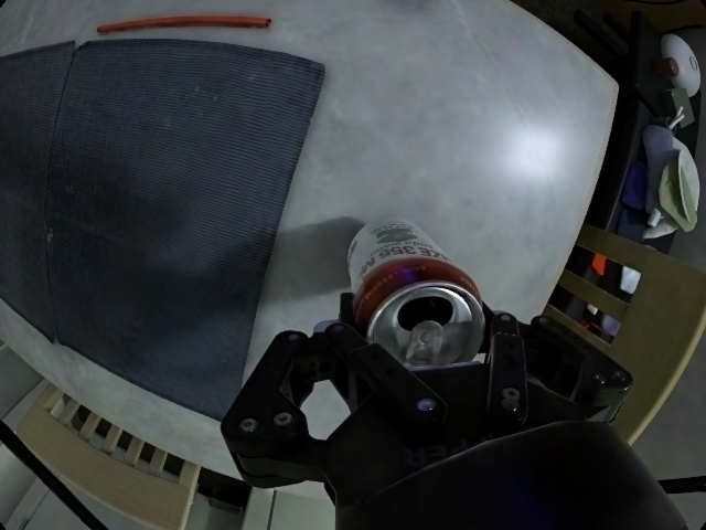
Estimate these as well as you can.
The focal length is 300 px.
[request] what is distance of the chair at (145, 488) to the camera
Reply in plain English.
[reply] Close to 336 mm.
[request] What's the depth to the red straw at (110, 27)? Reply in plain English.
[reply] Somewhere near 179 mm.
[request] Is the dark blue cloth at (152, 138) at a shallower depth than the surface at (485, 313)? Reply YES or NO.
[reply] NO
